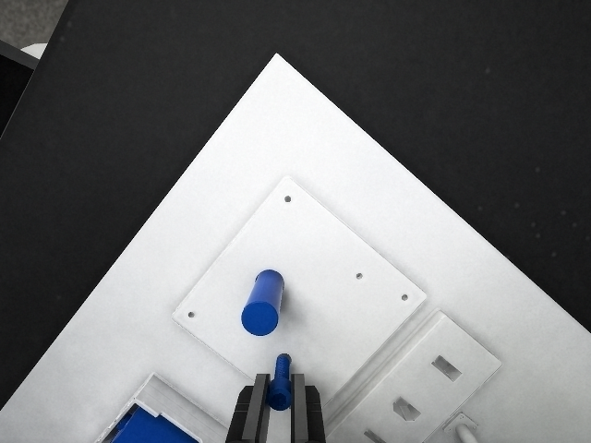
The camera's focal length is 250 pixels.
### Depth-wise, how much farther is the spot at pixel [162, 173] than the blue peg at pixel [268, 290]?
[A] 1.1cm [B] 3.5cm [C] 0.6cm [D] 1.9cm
B

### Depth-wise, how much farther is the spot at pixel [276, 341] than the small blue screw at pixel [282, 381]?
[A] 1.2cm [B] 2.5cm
B

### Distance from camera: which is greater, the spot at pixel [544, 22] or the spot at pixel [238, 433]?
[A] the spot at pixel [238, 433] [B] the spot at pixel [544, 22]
B

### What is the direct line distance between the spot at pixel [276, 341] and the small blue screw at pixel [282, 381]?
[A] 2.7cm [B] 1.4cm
A

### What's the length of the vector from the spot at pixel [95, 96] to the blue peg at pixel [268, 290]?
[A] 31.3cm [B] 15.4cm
B

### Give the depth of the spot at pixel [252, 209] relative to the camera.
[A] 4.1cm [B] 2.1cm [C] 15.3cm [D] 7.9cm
C

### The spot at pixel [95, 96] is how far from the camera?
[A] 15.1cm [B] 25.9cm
A

